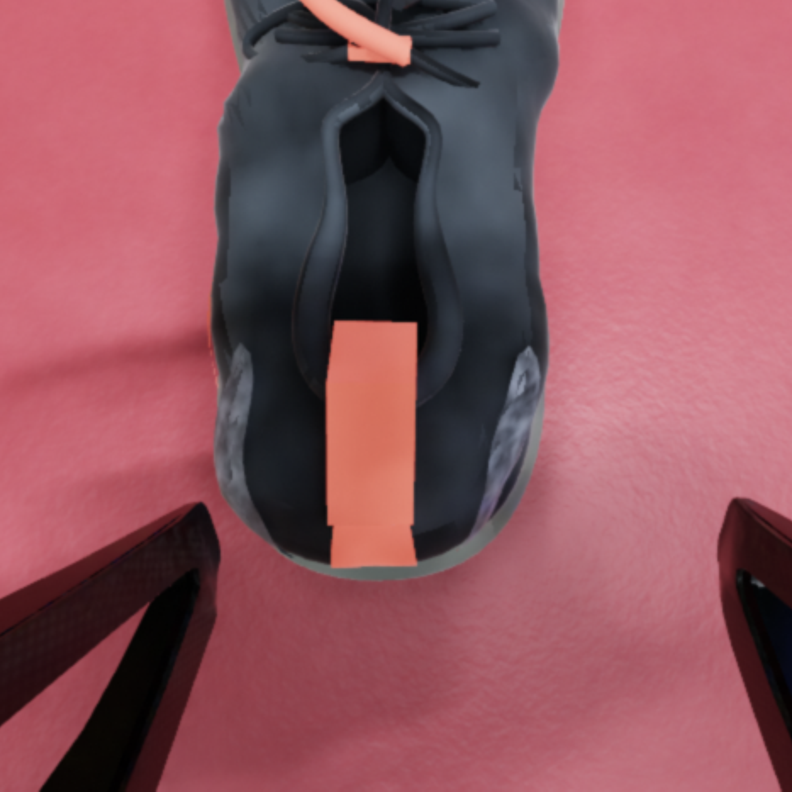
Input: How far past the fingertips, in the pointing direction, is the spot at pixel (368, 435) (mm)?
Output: 11
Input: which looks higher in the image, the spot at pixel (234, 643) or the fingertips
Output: the fingertips
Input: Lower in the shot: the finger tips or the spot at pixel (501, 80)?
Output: the finger tips
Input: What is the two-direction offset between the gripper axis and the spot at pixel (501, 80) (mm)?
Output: right: 9, then up: 74
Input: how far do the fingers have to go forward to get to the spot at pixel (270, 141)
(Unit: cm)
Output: 5.4
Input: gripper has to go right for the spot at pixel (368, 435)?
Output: nope
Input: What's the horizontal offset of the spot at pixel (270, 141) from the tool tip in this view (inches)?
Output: left: 1.7
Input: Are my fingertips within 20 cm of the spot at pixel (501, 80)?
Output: yep
